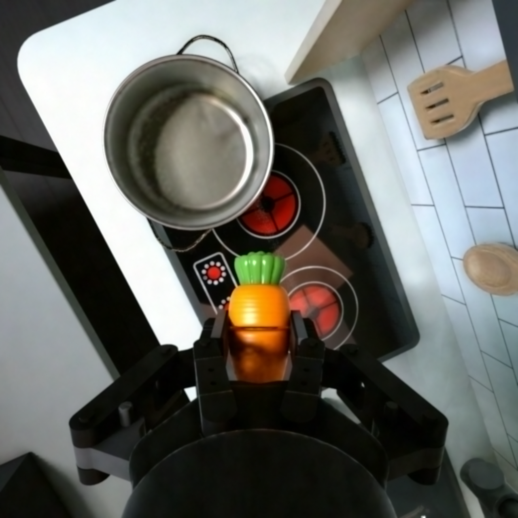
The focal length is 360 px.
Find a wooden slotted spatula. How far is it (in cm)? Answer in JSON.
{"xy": [487, 82], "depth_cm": 17.9}
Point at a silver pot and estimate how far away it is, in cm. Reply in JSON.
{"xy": [196, 154], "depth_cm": 30.6}
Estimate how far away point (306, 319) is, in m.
0.212
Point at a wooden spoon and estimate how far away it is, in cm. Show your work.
Position in the image: (493, 261)
Edge pixels: (490, 242), (490, 293)
Apparent span = 293 - 242 = 51 px
Real span ≈ 3.5 cm
Distance = focal length · real span / apparent span = 360 · 3.5 / 51 = 24.7 cm
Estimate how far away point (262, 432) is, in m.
0.087
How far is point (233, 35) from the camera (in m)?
0.298
